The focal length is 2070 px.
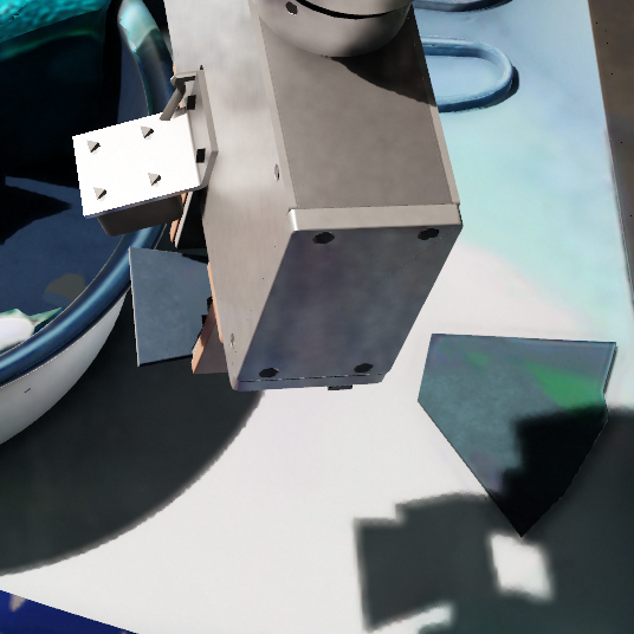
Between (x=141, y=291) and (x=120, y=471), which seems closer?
(x=141, y=291)

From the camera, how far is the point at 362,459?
2.630 feet

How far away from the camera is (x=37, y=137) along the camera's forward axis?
85.4cm

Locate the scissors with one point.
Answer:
(446, 45)

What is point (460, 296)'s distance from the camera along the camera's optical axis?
2.772 feet

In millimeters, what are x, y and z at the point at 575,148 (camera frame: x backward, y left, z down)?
(-889, -110, -72)

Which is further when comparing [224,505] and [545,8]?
[545,8]

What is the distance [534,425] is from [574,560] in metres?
0.06

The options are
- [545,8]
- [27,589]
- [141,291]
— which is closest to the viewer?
[141,291]

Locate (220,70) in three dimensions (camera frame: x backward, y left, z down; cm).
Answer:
(-55.9, 2.6, -6.6)

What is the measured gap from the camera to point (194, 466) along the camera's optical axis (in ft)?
2.61

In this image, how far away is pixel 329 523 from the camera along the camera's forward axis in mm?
786

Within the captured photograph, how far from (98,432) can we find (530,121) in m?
0.24

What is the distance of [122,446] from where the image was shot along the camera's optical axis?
80.0cm

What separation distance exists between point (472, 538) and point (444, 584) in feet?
0.07

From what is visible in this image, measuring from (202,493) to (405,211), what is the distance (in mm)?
308

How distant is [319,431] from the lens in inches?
31.80

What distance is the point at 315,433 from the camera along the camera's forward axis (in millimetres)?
807
